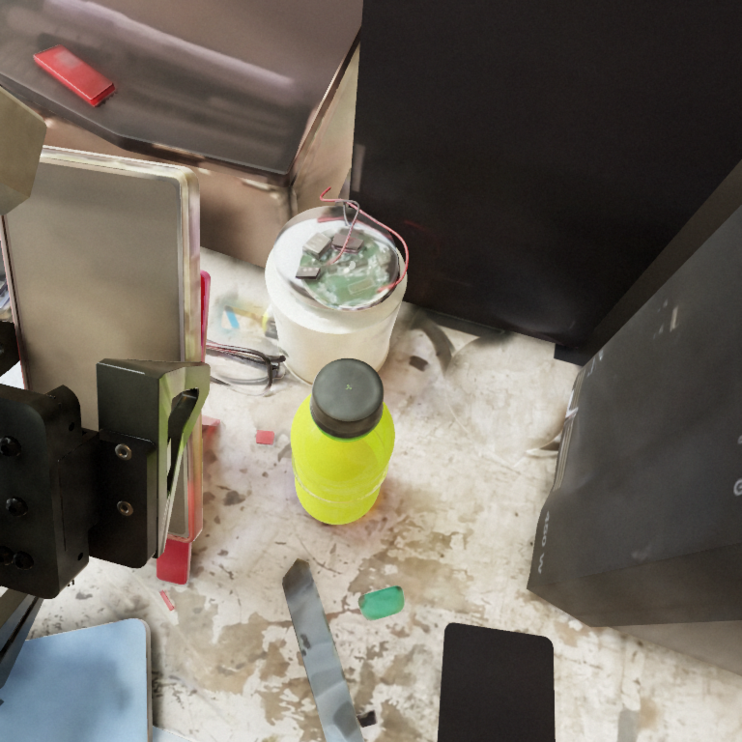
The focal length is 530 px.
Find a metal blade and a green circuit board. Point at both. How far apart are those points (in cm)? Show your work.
Metal blade: at (299, 575), depth ≈ 35.0 cm
Green circuit board: at (363, 282), depth ≈ 32.4 cm
Difference in the image plane ≈ 19.3 cm
Depth difference = 35.0 - 32.4 = 2.6 cm
Straight-line distance = √(difference in the image plane² + depth difference²) = √(19.3² + 2.6²) = 19.5 cm
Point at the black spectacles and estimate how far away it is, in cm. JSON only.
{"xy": [279, 373], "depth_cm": 40.3}
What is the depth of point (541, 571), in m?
0.33
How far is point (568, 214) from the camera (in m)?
0.33
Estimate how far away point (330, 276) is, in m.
0.32
